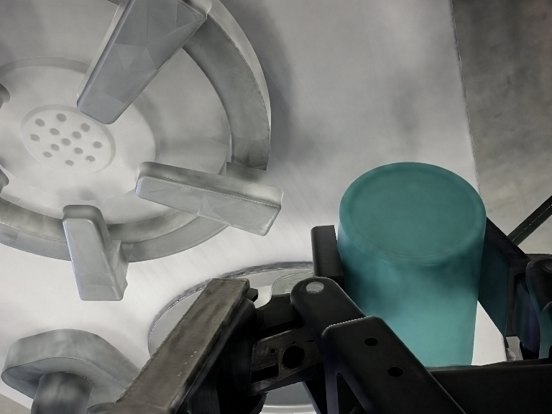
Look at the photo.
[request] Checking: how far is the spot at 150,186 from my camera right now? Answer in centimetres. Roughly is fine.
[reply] ~17 centimetres
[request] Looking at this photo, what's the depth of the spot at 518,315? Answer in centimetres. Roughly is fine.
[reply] ~13 centimetres
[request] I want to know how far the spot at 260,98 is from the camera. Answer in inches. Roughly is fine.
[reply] ~6 inches
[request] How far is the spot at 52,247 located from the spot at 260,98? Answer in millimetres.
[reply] ~109 millimetres
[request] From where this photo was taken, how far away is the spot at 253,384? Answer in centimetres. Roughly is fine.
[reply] ~12 centimetres
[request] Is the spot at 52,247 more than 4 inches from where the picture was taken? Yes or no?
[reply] yes
